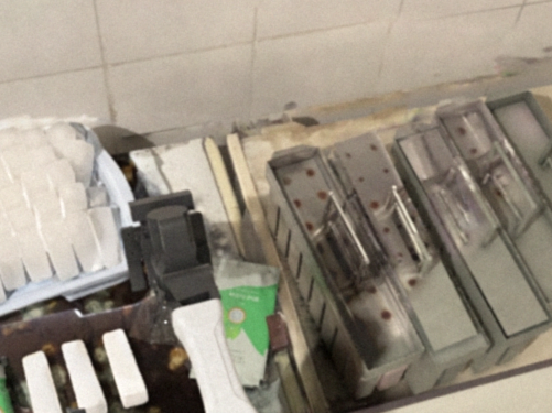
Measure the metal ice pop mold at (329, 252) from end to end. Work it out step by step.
True span ≈ 46.3 cm
Endpoints: (279, 149), (393, 385)
Span in the image = √((393 - 279)² + (385 - 149)²) = 262 px
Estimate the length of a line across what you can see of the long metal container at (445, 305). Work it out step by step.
True span ≈ 40.5 cm
Endpoints: (353, 137), (455, 342)
Span in the image = √((455 - 353)² + (342 - 137)²) = 229 px
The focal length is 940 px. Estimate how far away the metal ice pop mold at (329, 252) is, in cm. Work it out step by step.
Depth = focal length × true span / span in the image = 940 × 46.3 / 262 = 166.1 cm
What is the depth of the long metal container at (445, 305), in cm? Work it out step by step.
Depth = focal length × true span / span in the image = 940 × 40.5 / 229 = 166.2 cm
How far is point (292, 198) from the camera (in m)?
1.67
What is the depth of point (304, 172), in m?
1.70
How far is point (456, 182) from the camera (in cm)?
169.8
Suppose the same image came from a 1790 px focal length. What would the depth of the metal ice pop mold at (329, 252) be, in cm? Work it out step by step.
Depth = focal length × true span / span in the image = 1790 × 46.3 / 262 = 316.3 cm
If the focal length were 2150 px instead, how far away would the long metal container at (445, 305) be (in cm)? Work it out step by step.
Depth = focal length × true span / span in the image = 2150 × 40.5 / 229 = 380.2 cm
